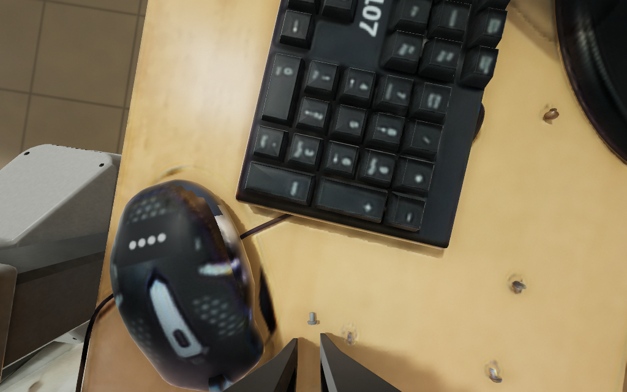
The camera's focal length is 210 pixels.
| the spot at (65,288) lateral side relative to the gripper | Left |
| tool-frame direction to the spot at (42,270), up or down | Down |
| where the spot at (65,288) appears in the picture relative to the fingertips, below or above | Above |
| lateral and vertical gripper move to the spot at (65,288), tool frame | Left by 0.368 m, down by 0.048 m |
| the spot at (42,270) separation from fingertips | 0.403 m |
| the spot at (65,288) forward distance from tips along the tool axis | 0.188 m |
